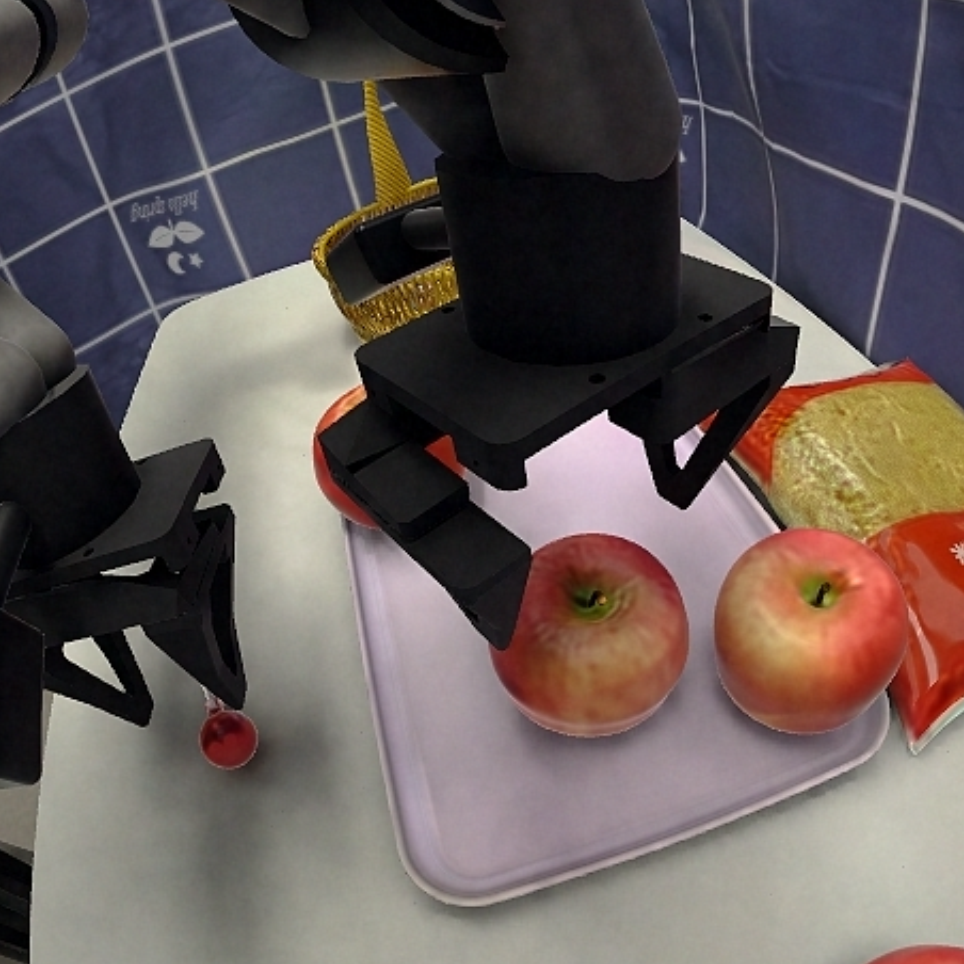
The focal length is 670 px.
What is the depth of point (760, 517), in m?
0.328
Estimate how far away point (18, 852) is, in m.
0.751
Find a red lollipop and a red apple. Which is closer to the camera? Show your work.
Red lollipop: at (235, 749), depth: about 27.7 cm
Red apple: at (628, 604), depth: about 24.3 cm
Comparison: 24.3 < 27.7
Answer: red apple
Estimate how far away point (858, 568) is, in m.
0.228
